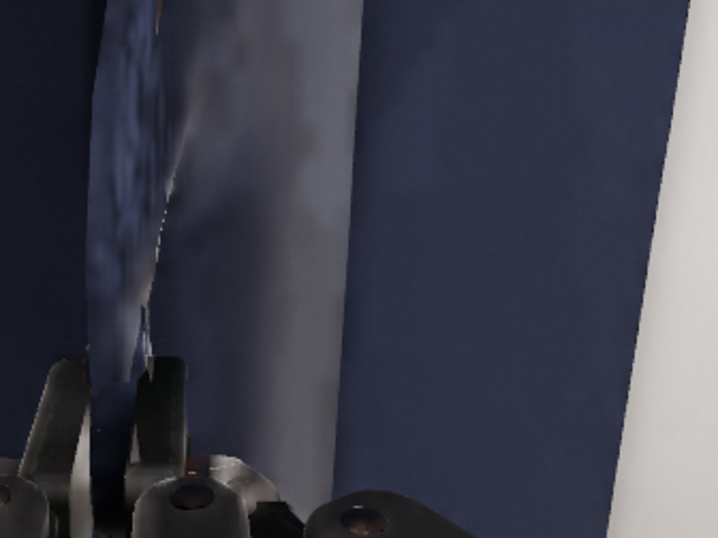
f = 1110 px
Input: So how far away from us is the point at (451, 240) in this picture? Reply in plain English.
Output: Seen from the camera, the point at (451, 240) lies at a depth of 28.1 cm.
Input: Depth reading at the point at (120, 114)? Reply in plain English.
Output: The point at (120, 114) is at a depth of 14.0 cm.
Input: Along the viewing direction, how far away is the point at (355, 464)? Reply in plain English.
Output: The point at (355, 464) lies at roughly 28.7 cm from the camera.
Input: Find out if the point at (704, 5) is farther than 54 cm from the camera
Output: No.
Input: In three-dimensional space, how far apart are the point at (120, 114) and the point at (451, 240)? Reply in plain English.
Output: The segment joining the point at (120, 114) and the point at (451, 240) has a length of 15.1 cm.
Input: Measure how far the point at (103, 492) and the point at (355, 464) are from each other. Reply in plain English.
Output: The point at (355, 464) lies at a distance from the point at (103, 492) of about 14.2 cm.
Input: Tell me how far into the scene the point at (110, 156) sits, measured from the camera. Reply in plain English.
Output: In camera coordinates, the point at (110, 156) has a depth of 14.1 cm.
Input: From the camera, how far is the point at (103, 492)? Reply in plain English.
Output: The estimated depth of the point at (103, 492) from the camera is 15.0 cm.
